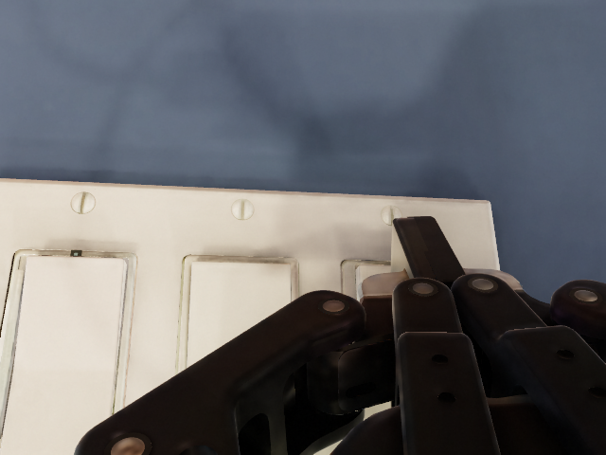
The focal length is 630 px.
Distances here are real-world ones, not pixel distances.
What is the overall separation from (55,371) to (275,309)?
59 millimetres

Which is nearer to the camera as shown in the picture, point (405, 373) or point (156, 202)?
point (405, 373)

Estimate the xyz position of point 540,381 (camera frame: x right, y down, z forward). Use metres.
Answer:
(0.035, 0.022, 0.091)

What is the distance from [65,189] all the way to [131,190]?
0.061ft

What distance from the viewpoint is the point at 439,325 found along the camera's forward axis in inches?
4.38

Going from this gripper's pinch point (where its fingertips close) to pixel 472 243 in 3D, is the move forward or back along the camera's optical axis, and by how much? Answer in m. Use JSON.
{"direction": "forward", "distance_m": 0.023}

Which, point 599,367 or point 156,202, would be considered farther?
point 156,202

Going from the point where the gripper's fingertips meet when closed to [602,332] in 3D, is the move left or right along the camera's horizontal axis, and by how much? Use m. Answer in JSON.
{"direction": "right", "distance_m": 0.025}

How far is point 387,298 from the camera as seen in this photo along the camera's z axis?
0.434 ft

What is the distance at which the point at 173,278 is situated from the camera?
17.7cm

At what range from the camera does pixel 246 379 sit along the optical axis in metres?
0.099

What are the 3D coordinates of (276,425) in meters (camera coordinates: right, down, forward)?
(-0.004, 0.034, 0.107)

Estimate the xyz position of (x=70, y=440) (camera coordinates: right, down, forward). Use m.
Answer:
(-0.058, 0.053, 0.155)

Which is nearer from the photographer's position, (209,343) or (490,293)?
(490,293)

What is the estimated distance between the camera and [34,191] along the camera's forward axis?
0.181 metres

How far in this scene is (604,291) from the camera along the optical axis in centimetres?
12.0

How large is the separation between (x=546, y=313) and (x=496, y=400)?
0.034 meters

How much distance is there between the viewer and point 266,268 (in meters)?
0.176

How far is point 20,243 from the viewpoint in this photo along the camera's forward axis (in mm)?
174

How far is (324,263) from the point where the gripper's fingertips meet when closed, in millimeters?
27

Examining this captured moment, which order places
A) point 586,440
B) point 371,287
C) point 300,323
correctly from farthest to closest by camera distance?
point 371,287 > point 300,323 > point 586,440

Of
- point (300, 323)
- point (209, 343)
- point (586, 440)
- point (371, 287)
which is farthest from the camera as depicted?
point (209, 343)

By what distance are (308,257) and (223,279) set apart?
0.087ft

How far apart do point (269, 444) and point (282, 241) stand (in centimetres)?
8.5

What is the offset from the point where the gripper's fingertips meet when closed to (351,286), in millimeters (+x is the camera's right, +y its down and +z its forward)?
(-15, 11, 12)

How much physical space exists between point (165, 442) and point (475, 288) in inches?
2.63

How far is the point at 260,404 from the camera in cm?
10.2
